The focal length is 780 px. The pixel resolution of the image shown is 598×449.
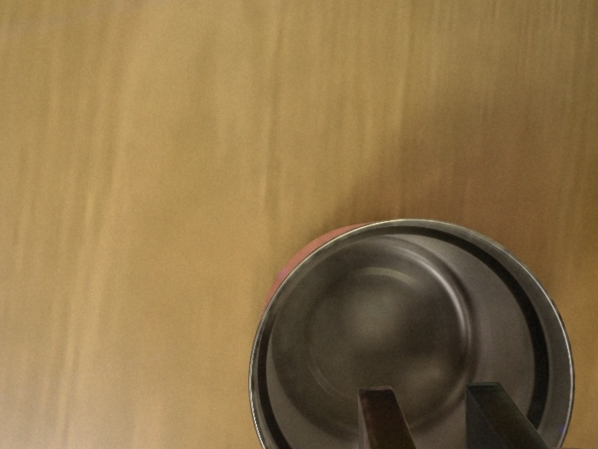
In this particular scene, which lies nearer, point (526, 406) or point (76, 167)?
point (526, 406)

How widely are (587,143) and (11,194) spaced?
220 millimetres

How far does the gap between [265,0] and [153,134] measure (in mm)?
67

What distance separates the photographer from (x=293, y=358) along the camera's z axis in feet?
0.936

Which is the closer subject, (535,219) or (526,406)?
(526,406)

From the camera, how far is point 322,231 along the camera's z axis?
29.6 cm

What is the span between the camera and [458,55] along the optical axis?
0.298m

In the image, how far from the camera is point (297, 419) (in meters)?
0.264

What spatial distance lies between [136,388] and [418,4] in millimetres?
181

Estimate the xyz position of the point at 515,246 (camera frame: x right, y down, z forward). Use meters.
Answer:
(0.083, 0.008, 0.297)

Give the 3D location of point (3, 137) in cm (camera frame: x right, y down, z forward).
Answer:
(-11.2, -3.3, 29.4)

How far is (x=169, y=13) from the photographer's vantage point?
0.971 ft

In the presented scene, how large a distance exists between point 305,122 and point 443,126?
0.173 feet

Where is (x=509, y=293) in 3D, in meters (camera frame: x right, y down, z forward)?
(0.060, 0.020, 0.223)

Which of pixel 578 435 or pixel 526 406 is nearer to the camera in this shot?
pixel 526 406

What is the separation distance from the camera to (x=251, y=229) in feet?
0.970

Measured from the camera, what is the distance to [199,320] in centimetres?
29.5

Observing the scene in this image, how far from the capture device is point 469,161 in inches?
11.71

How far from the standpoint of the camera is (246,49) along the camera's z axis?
0.296 metres

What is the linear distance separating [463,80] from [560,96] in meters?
0.038

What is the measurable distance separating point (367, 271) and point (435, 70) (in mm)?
82
